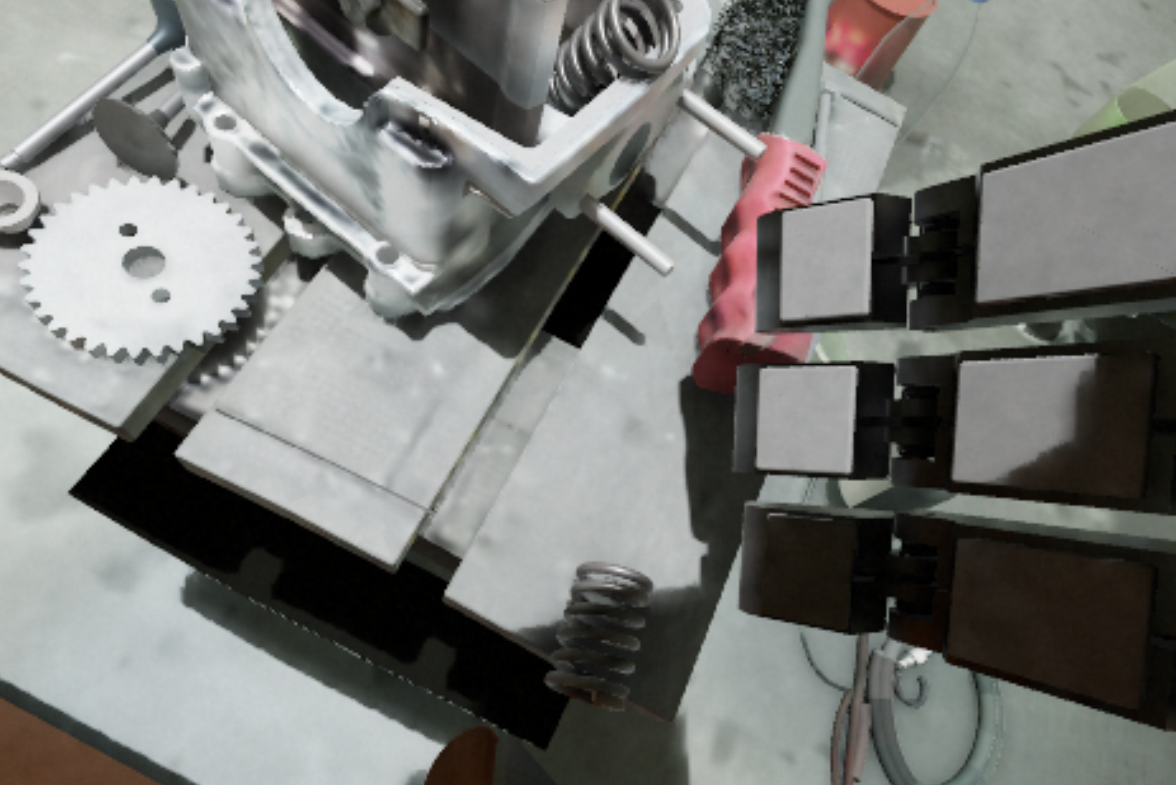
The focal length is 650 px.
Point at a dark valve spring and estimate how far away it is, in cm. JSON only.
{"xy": [651, 69], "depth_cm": 17.2}
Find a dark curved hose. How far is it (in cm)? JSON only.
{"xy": [897, 771], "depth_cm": 52.6}
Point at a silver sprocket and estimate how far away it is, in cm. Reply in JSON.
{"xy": [74, 285], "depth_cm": 19.4}
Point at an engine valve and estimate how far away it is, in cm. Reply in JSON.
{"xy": [171, 34], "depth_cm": 22.2}
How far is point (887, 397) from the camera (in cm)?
16.0
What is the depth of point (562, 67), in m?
0.19
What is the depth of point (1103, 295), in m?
0.12
